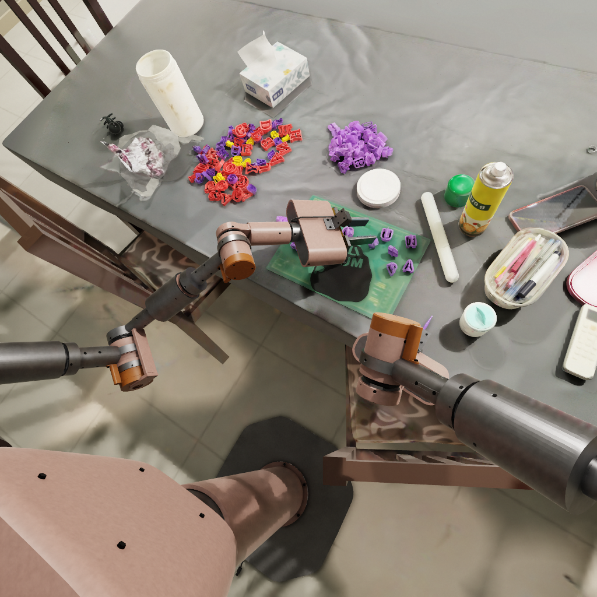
[INFO] distance from camera to the yellow spray can at (493, 193) (cm): 68
[INFO] the tissue box at (287, 73) depth (cm): 102
[INFO] distance from the yellow spray can at (493, 193) to the tissue box at (287, 73) (cm): 66
